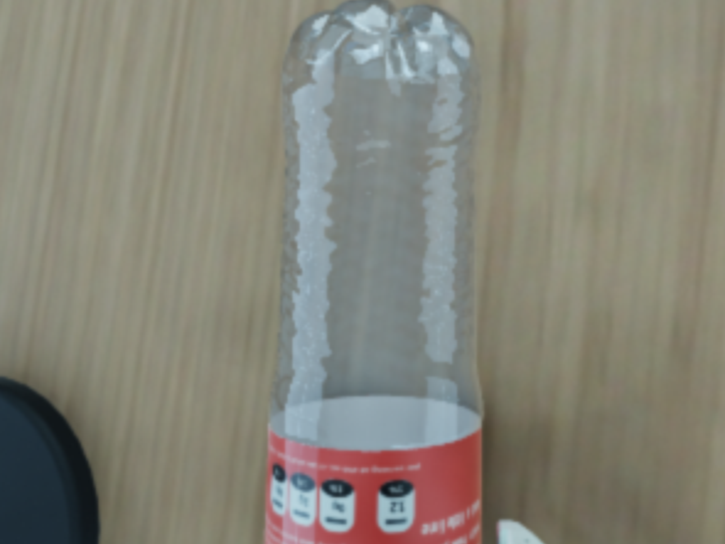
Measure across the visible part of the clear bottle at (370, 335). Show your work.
Real size ≈ 5.7 cm
Edge pixels: (277, 332), (476, 339)
Size in pixels = sqrt((476 - 277)^2 + (339 - 332)^2) = 199 px
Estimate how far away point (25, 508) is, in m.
0.262
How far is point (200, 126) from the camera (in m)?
0.272
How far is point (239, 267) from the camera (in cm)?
26.1
